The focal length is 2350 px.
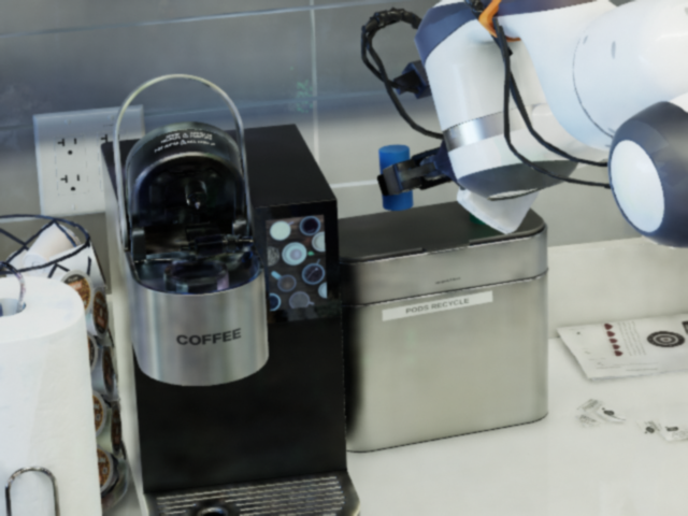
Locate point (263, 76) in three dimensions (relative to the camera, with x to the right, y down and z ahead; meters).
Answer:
(-0.086, -0.195, 2.529)

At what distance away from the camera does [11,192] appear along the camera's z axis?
2518 mm

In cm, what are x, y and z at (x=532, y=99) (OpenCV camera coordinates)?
(16.4, -13.8, 204.6)

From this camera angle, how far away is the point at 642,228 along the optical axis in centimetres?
169.2

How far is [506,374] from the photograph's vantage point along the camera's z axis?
8.066 ft

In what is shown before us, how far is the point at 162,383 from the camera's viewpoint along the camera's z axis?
7.366ft

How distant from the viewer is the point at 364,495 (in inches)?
92.73

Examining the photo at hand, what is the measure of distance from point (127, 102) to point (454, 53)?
12.98 inches

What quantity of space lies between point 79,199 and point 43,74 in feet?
0.471

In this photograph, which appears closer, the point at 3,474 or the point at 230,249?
the point at 3,474

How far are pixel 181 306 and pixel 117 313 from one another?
295 millimetres

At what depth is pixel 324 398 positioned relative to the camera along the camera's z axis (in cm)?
228.4

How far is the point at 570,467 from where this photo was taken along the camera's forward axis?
7.861 feet

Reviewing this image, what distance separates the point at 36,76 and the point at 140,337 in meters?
0.448

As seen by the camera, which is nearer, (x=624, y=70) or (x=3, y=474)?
(x=624, y=70)

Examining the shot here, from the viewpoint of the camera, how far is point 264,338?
2.157m

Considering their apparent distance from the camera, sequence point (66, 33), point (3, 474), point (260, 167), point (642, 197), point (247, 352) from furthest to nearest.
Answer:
point (66, 33) > point (260, 167) > point (247, 352) > point (3, 474) > point (642, 197)

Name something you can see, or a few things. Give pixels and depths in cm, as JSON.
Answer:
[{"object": "printed paper sheet", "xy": [611, 355], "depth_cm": 262.2}, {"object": "black coffee machine", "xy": [224, 359], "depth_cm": 211.9}]
